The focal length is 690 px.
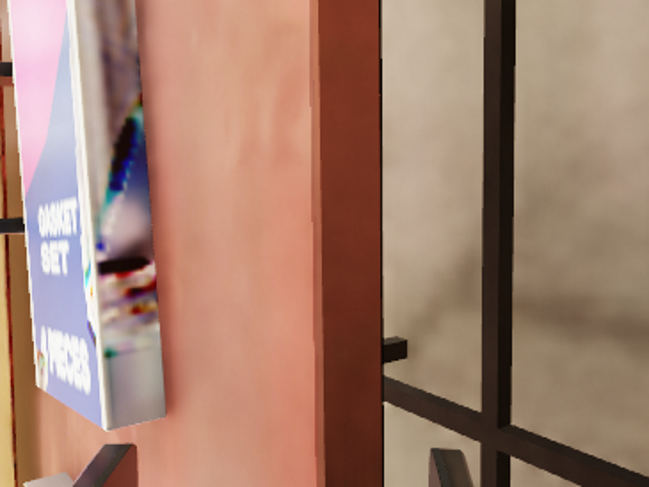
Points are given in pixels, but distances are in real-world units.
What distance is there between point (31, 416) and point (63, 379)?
0.598 feet

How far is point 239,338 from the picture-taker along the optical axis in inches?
7.61

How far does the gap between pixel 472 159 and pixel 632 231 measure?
0.384 metres

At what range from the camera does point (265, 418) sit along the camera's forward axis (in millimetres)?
184

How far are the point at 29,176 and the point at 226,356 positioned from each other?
0.145m

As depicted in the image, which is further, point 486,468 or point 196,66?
point 486,468

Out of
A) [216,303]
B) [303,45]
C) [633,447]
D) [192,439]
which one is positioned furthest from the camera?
[633,447]

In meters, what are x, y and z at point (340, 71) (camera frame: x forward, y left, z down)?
(0.158, -0.004, -0.039)

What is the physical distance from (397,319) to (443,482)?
1580 millimetres

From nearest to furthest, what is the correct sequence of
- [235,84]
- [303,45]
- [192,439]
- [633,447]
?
[303,45] → [235,84] → [192,439] → [633,447]

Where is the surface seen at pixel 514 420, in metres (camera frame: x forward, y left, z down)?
(1.425, -0.390, 0.362)

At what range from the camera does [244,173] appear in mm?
183

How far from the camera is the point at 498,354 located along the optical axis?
44.29 inches

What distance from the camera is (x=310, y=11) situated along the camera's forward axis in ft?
0.502

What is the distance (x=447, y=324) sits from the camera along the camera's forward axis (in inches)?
61.34

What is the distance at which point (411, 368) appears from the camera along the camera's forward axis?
5.494 ft

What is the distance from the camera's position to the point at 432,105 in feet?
4.997

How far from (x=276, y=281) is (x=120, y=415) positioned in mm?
92

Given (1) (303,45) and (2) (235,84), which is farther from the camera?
(2) (235,84)

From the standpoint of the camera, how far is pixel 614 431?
1237 mm

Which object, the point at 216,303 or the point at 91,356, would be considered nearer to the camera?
the point at 216,303

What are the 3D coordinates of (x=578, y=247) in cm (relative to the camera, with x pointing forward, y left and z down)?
(125.5, -46.4, 0.8)
